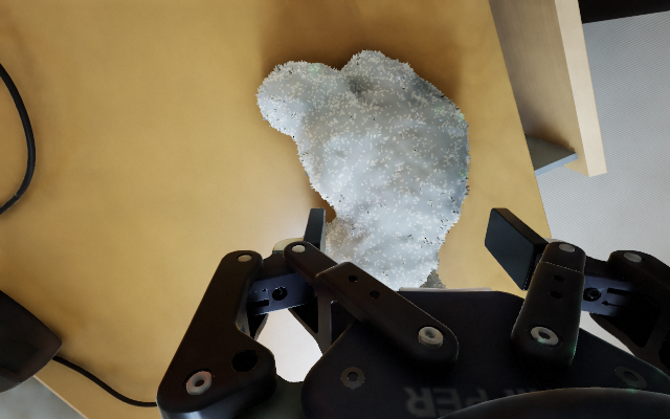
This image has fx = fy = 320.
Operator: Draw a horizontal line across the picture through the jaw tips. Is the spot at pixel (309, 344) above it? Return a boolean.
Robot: false
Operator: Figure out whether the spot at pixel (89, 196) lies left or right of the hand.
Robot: left
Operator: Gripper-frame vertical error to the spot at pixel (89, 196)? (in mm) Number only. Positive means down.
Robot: 11
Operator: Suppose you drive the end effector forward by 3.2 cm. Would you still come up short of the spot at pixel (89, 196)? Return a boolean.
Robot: true
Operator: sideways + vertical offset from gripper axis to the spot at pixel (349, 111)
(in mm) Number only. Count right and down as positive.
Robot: -29, -53
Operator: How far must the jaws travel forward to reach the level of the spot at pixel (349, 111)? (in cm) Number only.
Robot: 0.6
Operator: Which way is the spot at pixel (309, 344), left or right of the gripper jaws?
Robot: left
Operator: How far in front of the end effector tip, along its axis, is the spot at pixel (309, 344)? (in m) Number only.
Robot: 0.053
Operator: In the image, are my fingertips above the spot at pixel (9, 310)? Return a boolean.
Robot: true
